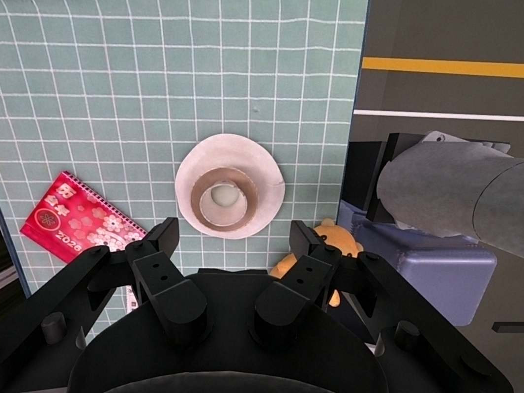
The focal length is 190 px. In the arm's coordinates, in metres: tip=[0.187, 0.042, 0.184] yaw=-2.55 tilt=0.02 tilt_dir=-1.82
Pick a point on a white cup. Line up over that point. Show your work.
White cup: pixel (229, 208)
Going straight down, the gripper lands at: (234, 186)
Gap right in the image ~ -0.010 m
Gap up in the image ~ -0.057 m
Image right, in the arm's axes = (cos(yaw), sin(yaw)) = (cos(-2.55), sin(-2.55)) = (-0.830, -0.558)
Image up, in the arm's axes = (-sin(yaw), cos(yaw)) = (0.558, -0.830)
Move = gap right * image right + gap up * image up = -0.010 * (-0.830, -0.558) + (-0.057) * (0.558, -0.830) = (-0.024, 0.053) m
Target = tip + move = (0.187, 0.042) + (-0.024, 0.053) = (0.163, 0.095) m
Length of the move = sqrt((-0.024)**2 + 0.053**2) = 0.058 m
Lined up to begin with (within 0.02 m)? 0.058 >= 0.02, so no
